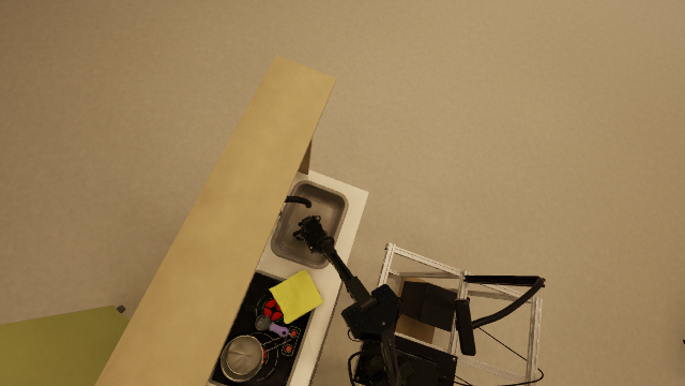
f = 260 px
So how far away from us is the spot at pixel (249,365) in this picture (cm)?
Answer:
66.0
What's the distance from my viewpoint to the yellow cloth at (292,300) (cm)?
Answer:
71.4
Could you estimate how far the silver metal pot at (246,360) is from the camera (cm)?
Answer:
66.2
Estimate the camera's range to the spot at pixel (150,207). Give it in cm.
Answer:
136.4
